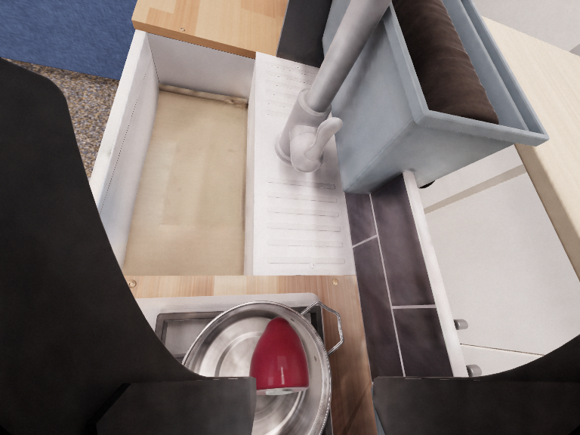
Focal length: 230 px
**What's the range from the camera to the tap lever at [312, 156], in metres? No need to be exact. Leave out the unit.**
0.22

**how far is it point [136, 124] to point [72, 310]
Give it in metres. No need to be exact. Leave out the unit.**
0.36

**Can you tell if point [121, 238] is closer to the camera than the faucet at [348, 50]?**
no

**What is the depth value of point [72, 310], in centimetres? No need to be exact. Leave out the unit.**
2

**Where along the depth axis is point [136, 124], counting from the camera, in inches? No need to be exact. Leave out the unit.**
12

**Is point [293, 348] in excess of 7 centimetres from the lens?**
yes

